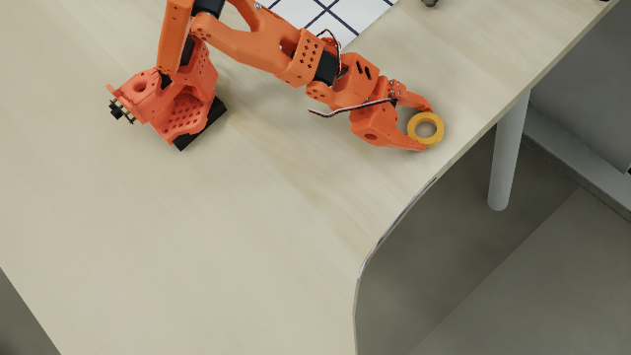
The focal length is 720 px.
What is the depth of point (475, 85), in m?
0.86
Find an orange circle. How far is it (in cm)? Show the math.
Position in the image: (410, 131)
Endpoints: (412, 118), (441, 138)
Apparent span = √((441 - 412)² + (138 - 118)²) = 35 px
True span ≈ 4.3 cm
Depth = focal length · true span / apparent span = 720 · 4.3 / 35 = 88.5 cm
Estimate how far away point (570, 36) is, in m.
0.86
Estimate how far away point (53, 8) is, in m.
1.02
